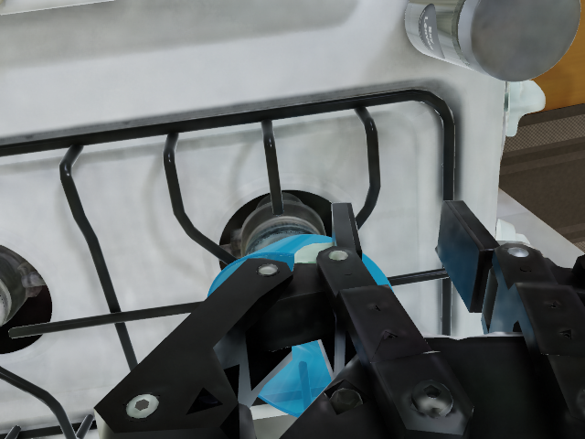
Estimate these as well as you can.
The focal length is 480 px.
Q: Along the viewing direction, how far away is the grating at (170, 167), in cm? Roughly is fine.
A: 27 cm.
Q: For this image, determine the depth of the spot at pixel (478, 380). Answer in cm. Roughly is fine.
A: 9 cm.
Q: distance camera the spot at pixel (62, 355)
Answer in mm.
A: 381 mm.
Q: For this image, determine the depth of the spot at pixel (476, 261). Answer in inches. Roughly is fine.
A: 5 in.
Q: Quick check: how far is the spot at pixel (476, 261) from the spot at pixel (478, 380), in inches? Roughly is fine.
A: 2 in.
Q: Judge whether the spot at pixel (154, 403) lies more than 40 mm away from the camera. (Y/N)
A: Y.
